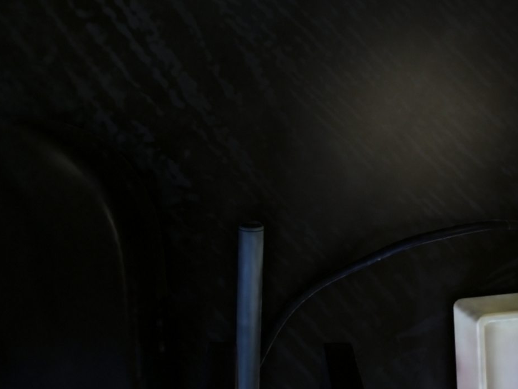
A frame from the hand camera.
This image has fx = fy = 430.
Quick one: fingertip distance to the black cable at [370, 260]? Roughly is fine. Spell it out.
Three inches.
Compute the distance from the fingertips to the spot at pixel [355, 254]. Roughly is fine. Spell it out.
Three inches.
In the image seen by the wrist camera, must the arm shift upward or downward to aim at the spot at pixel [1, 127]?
Up.
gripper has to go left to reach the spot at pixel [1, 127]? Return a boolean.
True
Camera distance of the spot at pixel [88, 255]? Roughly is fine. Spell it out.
Five inches.
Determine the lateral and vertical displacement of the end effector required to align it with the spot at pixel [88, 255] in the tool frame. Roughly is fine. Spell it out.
Two inches to the left / one inch up.
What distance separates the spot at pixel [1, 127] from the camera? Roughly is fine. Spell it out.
Five inches.
